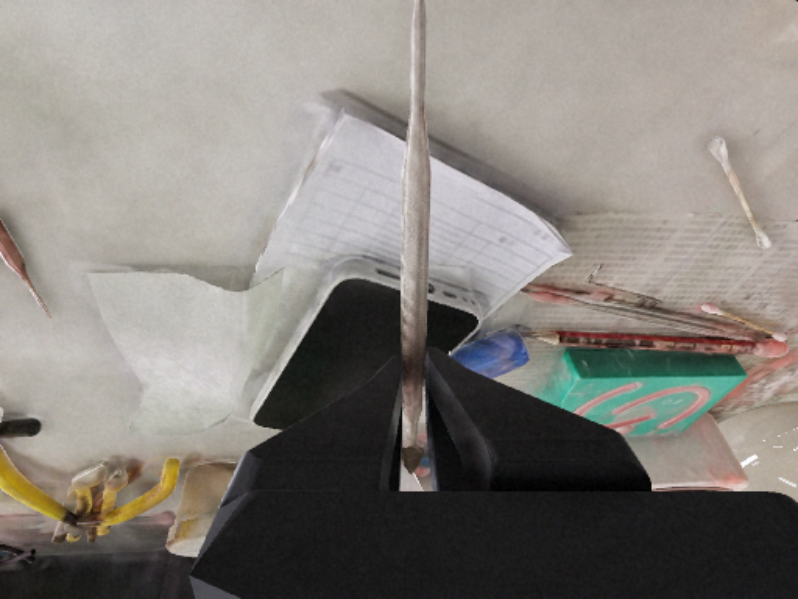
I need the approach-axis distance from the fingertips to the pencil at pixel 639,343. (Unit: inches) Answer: Approx. 3.6 in.
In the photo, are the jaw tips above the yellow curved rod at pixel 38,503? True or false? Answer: True.
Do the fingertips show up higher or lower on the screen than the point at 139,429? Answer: In the picture, the fingertips appear higher than the point at 139,429.
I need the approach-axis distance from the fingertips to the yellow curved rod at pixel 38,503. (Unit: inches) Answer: Approx. 4.2 in.
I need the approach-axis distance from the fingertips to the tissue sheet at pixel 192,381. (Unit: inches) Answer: Approx. 2.8 in.
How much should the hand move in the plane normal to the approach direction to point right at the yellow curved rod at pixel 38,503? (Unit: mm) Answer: Move 258 mm left and 181 mm down.
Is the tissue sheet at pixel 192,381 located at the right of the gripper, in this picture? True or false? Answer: false
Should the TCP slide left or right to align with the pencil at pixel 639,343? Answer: The answer is right.
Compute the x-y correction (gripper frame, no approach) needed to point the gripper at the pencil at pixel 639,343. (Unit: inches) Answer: It's 5.0 in right and 1.7 in down.
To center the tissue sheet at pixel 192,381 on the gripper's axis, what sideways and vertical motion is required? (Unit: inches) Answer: You'd move 4.3 in left and 2.1 in down.
